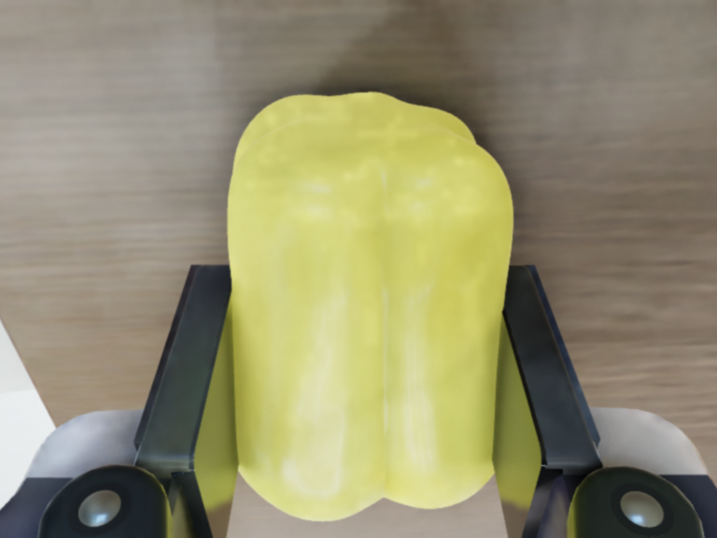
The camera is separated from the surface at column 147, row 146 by 4.3 inches.
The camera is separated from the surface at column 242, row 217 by 3.1 inches.
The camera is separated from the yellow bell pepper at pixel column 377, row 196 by 3.0 inches.
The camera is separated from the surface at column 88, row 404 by 5.8 inches.
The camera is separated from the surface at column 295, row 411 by 3.4 inches.
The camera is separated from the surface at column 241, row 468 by 3.7 inches.
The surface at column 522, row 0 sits 3.7 inches from the camera.
